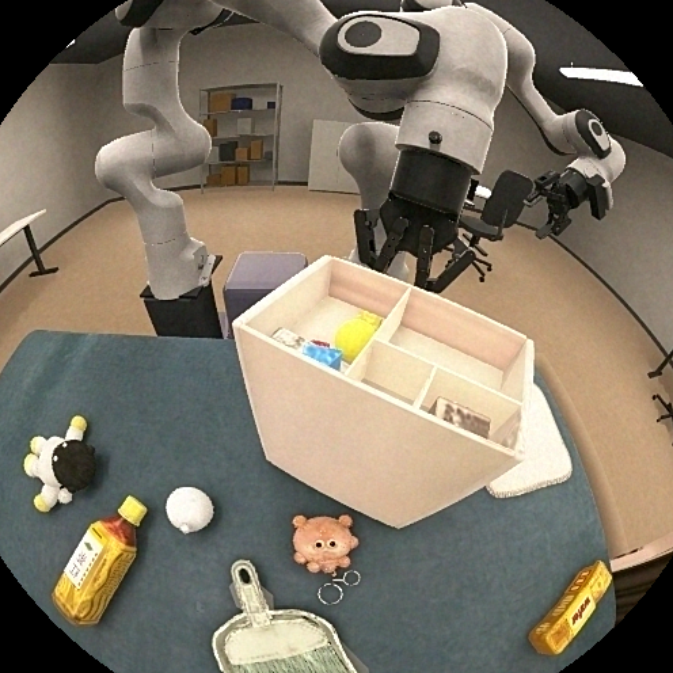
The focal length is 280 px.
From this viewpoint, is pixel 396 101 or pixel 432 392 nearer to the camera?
pixel 432 392

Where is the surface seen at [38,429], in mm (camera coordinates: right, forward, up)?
(-559, 273, -171)

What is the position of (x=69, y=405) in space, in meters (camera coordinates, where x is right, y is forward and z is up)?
(-0.499, 0.330, -0.126)

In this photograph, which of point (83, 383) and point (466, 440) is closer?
point (466, 440)

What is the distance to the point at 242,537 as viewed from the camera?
26.1 centimetres

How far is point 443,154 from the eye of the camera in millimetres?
180

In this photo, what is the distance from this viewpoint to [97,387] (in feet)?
1.22

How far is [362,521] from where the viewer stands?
0.971ft

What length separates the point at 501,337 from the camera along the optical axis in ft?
0.69

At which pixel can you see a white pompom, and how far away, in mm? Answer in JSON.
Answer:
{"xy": [197, 514], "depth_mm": 238}

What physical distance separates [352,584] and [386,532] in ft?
0.27

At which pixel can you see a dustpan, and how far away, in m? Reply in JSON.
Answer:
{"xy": [300, 650], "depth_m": 0.152}

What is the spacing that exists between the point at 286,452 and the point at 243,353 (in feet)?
0.47

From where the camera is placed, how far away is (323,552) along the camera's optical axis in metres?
0.23

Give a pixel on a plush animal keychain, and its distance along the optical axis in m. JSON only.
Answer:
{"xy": [329, 542], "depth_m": 0.236}

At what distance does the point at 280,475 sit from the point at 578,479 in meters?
0.54

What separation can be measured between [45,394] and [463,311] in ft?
2.38

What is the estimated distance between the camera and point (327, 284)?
27.0 centimetres

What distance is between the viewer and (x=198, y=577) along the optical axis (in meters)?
0.21

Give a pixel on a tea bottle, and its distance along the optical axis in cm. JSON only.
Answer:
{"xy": [101, 542], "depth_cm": 16.7}

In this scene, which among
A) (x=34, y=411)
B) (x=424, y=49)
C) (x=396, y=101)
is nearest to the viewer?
(x=424, y=49)
